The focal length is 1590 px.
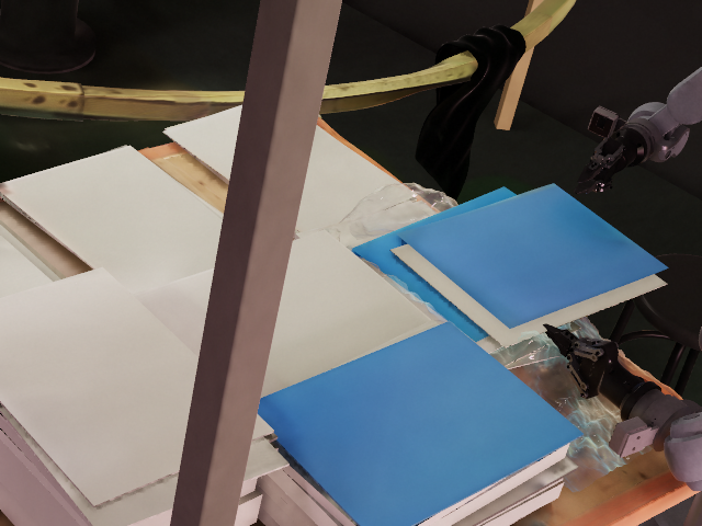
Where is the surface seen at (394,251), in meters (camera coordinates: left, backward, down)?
(-0.064, -2.359, -0.017)

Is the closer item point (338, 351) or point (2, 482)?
point (2, 482)

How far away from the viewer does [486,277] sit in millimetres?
2348

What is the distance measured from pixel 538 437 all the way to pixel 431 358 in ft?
0.591

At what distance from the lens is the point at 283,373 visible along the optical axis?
6.640ft

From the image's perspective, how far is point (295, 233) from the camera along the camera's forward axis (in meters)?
2.393

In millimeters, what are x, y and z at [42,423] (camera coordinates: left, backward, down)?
(349, -1795, 181)

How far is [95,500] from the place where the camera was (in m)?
1.717

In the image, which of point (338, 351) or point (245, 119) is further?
point (338, 351)

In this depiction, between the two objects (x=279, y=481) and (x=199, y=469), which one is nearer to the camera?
(x=199, y=469)

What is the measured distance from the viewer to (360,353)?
6.840 ft

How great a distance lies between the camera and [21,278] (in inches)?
87.01

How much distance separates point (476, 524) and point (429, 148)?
1.542 meters

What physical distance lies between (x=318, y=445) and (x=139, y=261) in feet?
1.789

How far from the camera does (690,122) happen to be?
2736 millimetres

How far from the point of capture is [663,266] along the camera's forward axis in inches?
97.20

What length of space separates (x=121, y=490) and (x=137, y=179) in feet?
2.779
